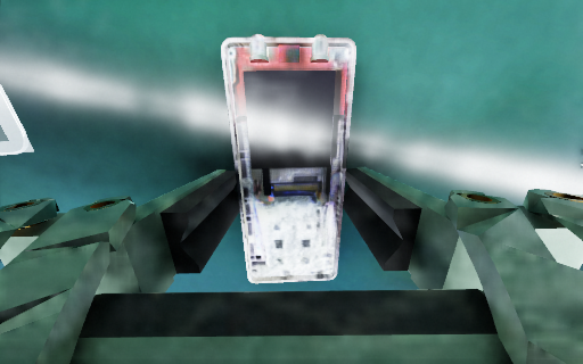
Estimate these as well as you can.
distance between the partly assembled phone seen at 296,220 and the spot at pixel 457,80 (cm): 12.0
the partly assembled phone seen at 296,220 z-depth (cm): 10.0
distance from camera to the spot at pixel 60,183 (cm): 12.0
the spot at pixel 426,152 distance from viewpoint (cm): 10.8
